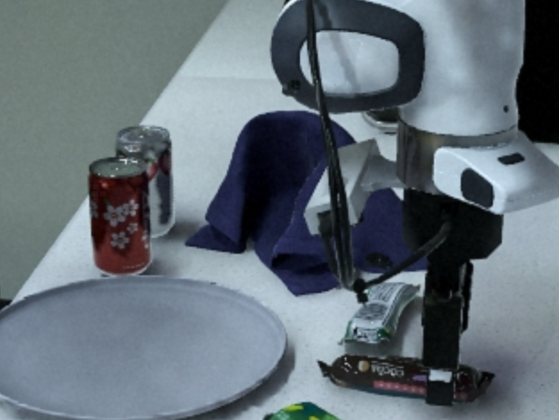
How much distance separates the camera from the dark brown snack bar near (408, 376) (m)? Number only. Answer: 1.08
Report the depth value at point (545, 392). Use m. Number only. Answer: 1.10
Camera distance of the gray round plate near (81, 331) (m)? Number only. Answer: 1.19
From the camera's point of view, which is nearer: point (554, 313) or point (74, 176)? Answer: point (554, 313)
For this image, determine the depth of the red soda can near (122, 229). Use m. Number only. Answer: 1.28
